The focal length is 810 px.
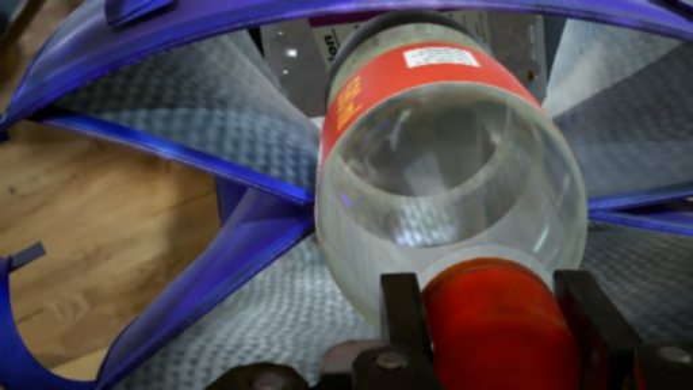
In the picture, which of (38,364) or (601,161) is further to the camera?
(601,161)

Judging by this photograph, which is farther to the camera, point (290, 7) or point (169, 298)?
point (169, 298)

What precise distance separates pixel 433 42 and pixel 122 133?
0.361ft

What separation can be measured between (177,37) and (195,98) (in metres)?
0.081

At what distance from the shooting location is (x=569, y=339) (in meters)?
0.143

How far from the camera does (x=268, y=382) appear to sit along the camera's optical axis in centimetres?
11.6

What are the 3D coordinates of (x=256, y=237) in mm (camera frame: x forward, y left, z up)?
(323, 36, -17)

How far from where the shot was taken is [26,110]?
25.7 cm

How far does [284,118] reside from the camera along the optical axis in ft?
1.240

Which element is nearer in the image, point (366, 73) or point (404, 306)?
point (404, 306)

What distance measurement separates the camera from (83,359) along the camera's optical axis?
4.210ft

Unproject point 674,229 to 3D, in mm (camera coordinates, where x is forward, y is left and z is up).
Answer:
(295, -119, -13)

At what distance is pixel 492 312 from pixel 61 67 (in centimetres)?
19.3

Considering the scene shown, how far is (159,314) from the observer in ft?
1.061

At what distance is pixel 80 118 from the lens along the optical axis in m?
0.276

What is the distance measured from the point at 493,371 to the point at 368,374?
0.115 ft

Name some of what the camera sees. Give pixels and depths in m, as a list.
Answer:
- clear plastic bottle (395,183): 0.183 m

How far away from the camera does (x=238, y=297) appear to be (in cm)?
51.0
